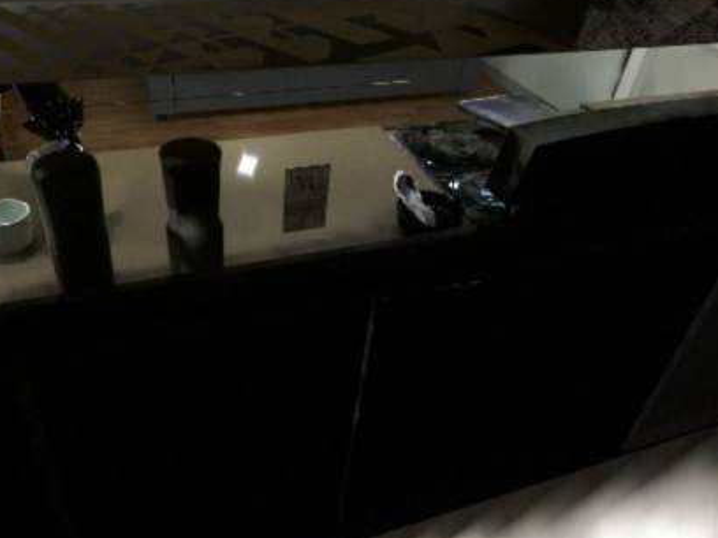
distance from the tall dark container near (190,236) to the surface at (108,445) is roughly 44.4 centimetres
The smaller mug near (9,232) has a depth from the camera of 110.8 centimetres.
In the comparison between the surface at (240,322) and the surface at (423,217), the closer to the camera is the surface at (240,322).
